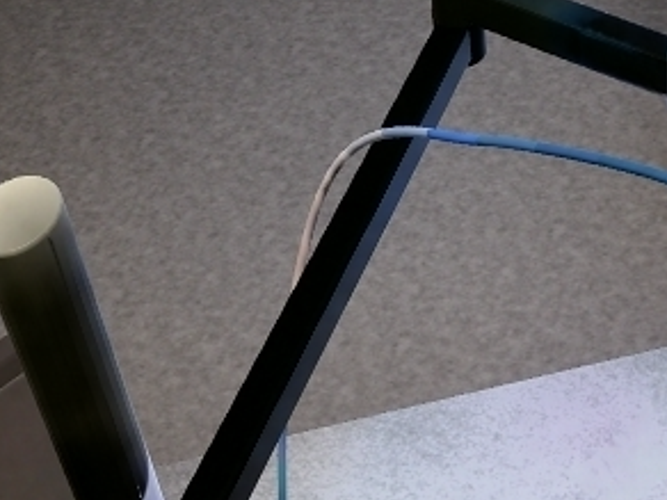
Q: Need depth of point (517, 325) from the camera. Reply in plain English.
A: Point (517, 325) lies at roughly 2.13 m from the camera.
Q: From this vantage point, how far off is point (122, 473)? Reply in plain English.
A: Looking through the camera, point (122, 473) is about 0.64 m away.
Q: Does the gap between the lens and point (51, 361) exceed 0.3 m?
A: yes
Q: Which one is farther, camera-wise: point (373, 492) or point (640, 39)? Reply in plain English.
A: Seen from the camera, of point (373, 492) and point (640, 39) the further one is point (373, 492).
